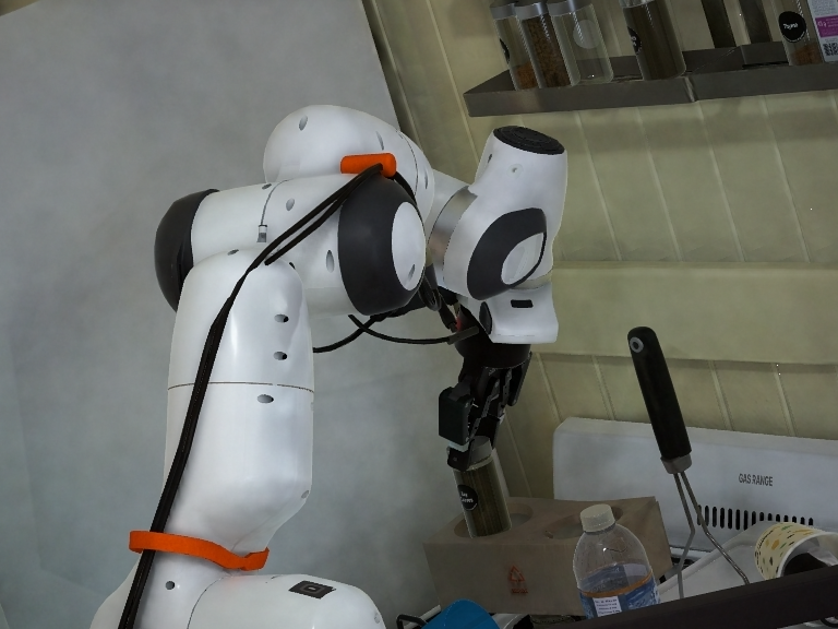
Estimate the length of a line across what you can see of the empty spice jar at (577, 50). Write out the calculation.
Physical size ≈ 4.2 cm
Edges: (561, 55), (603, 42)
Size in the image = √((603 − 561)² + (55 − 42)²) = 44 px
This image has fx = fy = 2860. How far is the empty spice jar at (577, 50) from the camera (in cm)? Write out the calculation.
Depth = focal length × physical size ÷ size in the image = 2860 × 4.2 ÷ 44 = 273.0 cm
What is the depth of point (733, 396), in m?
2.885
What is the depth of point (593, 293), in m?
2.943
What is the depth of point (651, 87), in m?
2.659
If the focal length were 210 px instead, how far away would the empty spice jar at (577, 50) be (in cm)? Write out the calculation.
Depth = focal length × physical size ÷ size in the image = 210 × 4.2 ÷ 44 = 20.0 cm
